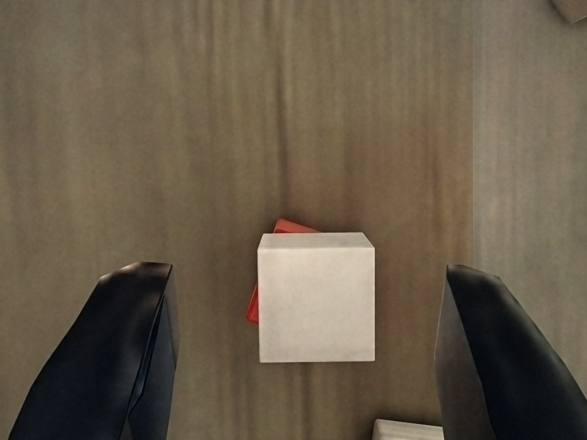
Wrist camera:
<question>Give me the range from the camera to the pale cube at (314, 303). (in millimeters)</question>
<answer>162 mm.</answer>
<question>Give me the range from the camera to the surface at (395, 429). (in millimeters)</question>
<answer>216 mm.</answer>
<question>Give me the range from the camera to the surface at (433, 142). (in millimeters)</question>
<answer>214 mm.</answer>
<question>Give me the range from the camera to the surface at (152, 334). (in millimeters)</question>
<answer>111 mm.</answer>
<question>Give me the range from the camera to the surface at (544, 217). (in millimeters)</question>
<answer>217 mm.</answer>
<question>Give me the range from the camera to the surface at (231, 155). (in millimeters)</question>
<answer>214 mm.</answer>
